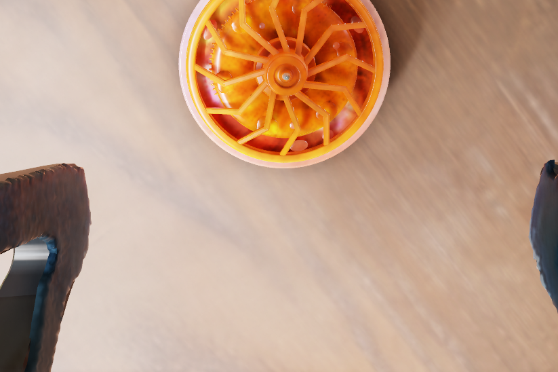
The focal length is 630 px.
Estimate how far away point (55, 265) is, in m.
0.09
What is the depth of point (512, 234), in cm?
18.5
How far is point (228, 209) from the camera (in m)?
0.18
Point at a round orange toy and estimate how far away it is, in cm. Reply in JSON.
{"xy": [251, 62], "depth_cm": 15.2}
